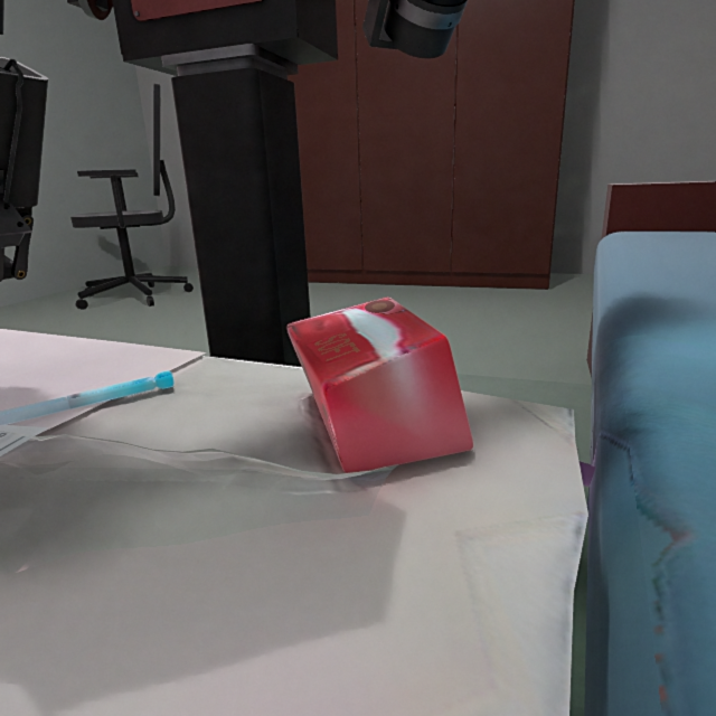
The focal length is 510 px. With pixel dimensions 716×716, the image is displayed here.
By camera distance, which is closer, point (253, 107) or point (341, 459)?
point (341, 459)

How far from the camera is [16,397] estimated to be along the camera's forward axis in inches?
16.05

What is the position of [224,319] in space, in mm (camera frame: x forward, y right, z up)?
(926, -244, 70)

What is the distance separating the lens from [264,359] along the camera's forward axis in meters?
0.927

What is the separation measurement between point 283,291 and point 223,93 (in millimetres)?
325

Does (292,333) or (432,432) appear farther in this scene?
(292,333)

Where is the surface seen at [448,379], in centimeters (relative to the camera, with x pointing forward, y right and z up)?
(29.7, 5.3, -1.3)

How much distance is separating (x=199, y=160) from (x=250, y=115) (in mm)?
118

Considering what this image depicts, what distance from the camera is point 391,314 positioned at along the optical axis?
1.174 feet

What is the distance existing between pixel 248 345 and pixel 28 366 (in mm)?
462

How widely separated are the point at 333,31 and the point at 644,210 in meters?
1.055

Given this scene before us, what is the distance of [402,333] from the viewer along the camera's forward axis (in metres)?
0.316

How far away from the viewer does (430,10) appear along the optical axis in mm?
435

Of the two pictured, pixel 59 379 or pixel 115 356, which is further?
pixel 115 356

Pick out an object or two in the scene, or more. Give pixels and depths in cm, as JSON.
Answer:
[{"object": "light blue pen", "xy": [53, 406], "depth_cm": 37.1}, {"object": "clear plastic package", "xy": [84, 505], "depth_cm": 20.7}, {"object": "red package", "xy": [370, 407], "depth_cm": 28.2}]

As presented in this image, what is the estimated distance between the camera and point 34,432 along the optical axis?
0.278m

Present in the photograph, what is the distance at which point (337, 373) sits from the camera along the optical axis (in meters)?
0.284

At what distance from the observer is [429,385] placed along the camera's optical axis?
0.293 m
